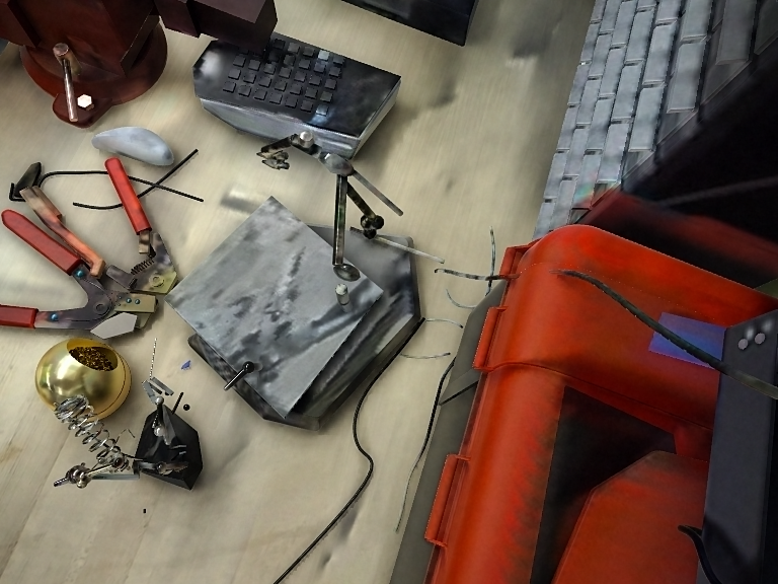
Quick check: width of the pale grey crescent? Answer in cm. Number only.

3.2

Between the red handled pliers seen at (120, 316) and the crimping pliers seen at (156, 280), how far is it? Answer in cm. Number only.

4.6

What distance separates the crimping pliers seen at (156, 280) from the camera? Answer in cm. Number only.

57.7

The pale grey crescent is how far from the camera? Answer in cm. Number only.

59.4

